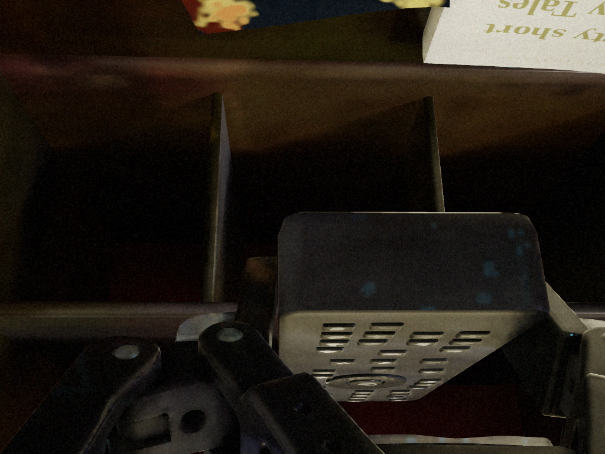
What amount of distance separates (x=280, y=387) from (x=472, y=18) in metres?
0.229

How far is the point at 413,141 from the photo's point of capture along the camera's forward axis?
38.5 cm

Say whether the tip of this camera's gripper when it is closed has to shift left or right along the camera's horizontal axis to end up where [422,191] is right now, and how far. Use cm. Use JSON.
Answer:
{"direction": "right", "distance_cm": 4.7}

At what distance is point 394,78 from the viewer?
342 millimetres

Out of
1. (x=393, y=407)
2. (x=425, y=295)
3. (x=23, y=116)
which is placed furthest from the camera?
(x=393, y=407)

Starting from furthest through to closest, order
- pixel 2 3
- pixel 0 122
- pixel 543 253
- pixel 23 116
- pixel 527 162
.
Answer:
1. pixel 543 253
2. pixel 527 162
3. pixel 23 116
4. pixel 0 122
5. pixel 2 3

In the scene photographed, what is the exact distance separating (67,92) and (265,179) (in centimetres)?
15.4

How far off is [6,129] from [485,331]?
296 mm

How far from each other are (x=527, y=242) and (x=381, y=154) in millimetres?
293

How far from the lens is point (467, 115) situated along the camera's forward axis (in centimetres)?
37.7

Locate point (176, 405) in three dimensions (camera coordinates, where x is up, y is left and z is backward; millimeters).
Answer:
(-32, 23, -112)

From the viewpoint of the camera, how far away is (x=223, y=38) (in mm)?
318

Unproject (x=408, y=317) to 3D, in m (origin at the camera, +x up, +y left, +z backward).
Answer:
(-0.019, -0.022, -0.130)

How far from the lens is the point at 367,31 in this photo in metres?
0.314

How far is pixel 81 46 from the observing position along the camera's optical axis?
324 millimetres

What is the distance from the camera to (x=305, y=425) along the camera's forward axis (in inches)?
3.47

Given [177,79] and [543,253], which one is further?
[543,253]

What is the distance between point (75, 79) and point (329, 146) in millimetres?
162

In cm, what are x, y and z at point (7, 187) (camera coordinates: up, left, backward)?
(2.2, 16.4, -34.3)

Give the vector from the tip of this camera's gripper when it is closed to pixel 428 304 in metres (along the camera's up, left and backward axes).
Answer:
(0.001, -0.003, 0.045)

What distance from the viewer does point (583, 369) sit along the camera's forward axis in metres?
0.112

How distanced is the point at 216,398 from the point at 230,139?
0.988 feet

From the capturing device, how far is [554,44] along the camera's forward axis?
0.953 feet

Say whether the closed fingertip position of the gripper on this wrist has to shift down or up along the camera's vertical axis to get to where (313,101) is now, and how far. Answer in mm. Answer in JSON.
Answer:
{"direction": "up", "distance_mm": 90}

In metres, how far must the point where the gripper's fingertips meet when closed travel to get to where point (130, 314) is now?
0.171

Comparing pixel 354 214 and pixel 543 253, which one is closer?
pixel 354 214
